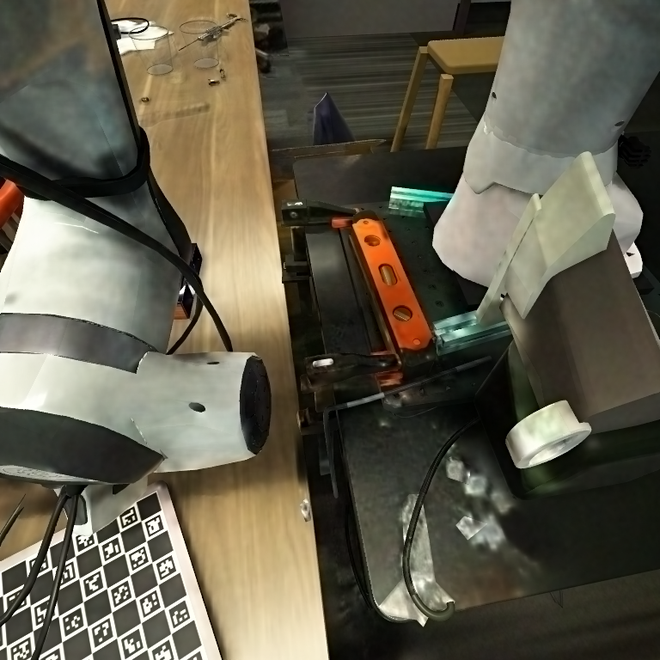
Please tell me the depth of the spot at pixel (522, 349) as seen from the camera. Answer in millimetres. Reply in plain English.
Somewhere near 246 mm.

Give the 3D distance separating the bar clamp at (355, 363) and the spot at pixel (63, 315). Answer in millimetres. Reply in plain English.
It comes to 224 mm.

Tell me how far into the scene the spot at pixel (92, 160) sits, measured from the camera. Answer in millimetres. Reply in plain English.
Around 172 mm.

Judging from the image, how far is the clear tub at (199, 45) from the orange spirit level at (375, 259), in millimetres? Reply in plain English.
roughly 949 mm

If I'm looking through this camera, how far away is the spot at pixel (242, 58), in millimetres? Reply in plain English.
Roughly 1092 mm from the viewpoint.

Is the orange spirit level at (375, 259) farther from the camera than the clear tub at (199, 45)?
nope

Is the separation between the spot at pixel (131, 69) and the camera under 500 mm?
nope

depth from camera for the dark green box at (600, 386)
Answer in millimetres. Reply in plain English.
Its depth is about 193 mm.

